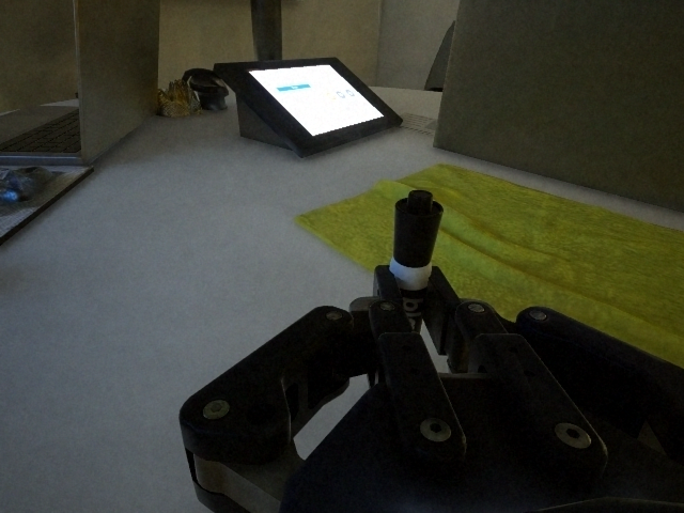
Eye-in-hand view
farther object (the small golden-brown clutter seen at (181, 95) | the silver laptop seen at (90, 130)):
The small golden-brown clutter
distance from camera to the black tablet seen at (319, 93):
66.2 cm
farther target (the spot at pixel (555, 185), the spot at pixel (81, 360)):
The spot at pixel (555, 185)
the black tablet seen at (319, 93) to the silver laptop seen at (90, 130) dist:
35.5 cm
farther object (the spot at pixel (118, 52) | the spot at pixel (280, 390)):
The spot at pixel (118, 52)
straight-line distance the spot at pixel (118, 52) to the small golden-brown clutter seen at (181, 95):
25.6 cm
